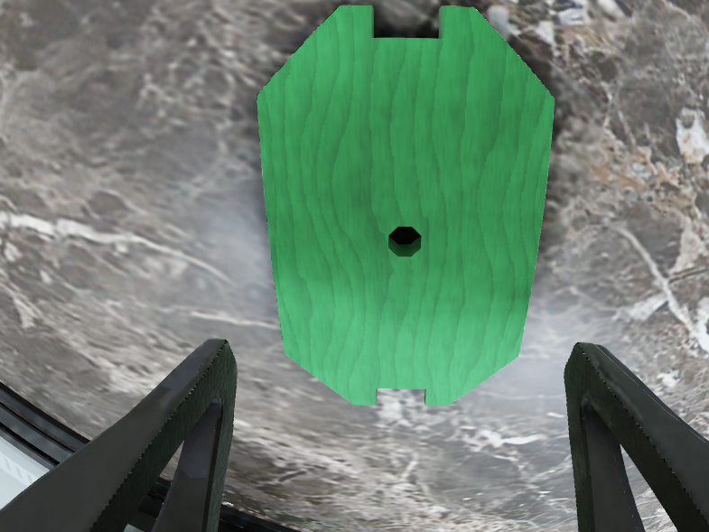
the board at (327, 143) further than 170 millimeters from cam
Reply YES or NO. NO.
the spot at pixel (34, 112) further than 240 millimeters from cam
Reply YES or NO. NO.
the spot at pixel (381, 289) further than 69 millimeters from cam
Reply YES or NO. YES.
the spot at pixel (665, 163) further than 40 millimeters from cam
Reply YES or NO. YES.
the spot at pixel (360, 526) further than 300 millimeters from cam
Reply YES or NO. NO.
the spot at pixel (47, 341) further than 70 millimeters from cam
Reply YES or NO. YES.
